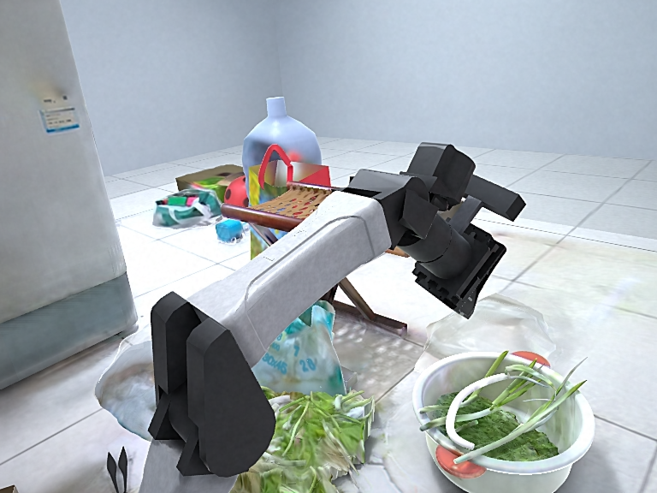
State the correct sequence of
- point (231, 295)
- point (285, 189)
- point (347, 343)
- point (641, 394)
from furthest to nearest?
1. point (285, 189)
2. point (347, 343)
3. point (641, 394)
4. point (231, 295)

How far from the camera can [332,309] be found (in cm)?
90.5

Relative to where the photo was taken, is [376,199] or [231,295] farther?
[376,199]

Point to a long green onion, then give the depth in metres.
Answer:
(474, 385), 0.741 metres

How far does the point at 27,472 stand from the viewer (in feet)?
2.55

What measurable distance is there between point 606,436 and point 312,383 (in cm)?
48.5

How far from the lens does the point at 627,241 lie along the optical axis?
1455 millimetres

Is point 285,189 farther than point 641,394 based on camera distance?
Yes

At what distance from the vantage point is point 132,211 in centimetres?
217.4

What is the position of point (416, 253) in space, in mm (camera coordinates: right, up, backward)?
(96, -8, -515)

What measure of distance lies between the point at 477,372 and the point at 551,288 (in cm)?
52.3

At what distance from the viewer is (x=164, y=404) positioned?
1.263 ft

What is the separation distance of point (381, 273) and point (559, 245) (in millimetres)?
582

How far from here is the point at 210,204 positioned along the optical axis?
6.406 feet

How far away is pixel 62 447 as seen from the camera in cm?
82.5

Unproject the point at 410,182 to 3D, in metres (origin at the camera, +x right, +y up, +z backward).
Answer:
(0.077, 0.060, -0.444)

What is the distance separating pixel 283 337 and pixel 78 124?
60.7cm

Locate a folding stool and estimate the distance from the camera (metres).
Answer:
[250,216], 0.937 metres

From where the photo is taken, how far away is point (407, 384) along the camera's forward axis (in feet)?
2.99
